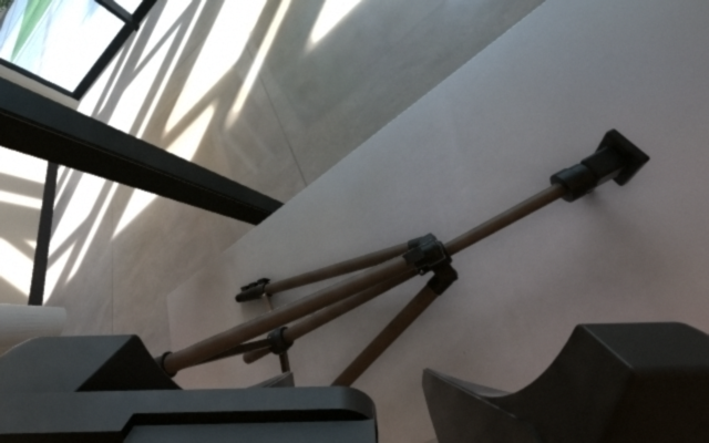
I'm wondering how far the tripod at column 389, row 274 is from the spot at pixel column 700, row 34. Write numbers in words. seventeen inches
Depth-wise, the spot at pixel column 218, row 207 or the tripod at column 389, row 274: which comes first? the tripod at column 389, row 274
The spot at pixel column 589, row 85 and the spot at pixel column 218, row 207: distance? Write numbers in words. twenty-seven inches
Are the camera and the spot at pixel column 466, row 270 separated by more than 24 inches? no
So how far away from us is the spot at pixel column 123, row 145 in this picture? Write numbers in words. eighteen inches
